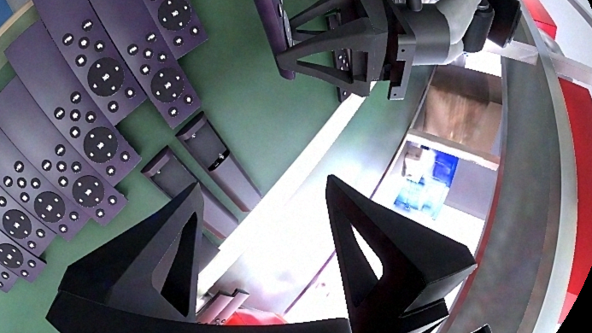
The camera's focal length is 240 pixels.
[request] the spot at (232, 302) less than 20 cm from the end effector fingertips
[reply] No
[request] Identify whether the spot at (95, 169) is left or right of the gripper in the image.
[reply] Left
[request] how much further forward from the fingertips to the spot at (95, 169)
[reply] Approx. 0.062 m
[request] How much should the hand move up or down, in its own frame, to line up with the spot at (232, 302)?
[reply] Down: 0.366 m
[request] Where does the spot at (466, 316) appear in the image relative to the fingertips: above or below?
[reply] Below
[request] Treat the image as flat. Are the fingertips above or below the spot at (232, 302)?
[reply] Above
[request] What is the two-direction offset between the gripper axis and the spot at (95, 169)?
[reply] Left: 0.158 m, down: 0.039 m
